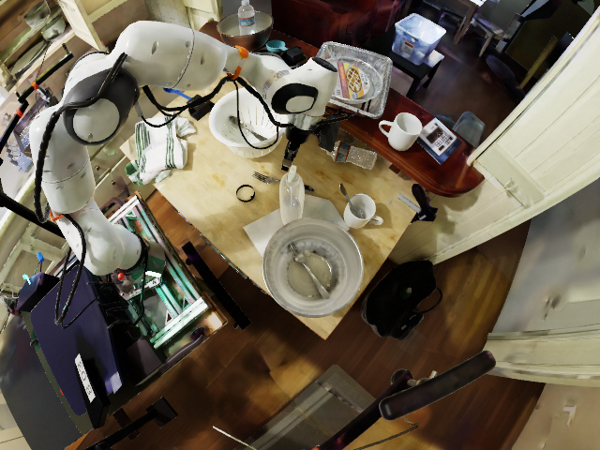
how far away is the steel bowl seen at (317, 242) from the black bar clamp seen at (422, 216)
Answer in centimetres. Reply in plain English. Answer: Around 38 centimetres.
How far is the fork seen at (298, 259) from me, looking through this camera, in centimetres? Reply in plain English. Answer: Estimated at 79 centimetres.
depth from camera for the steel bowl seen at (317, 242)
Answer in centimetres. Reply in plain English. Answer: Roughly 80 centimetres from the viewpoint.
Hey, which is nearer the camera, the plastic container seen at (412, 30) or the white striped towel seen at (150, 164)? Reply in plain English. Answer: That's the white striped towel.
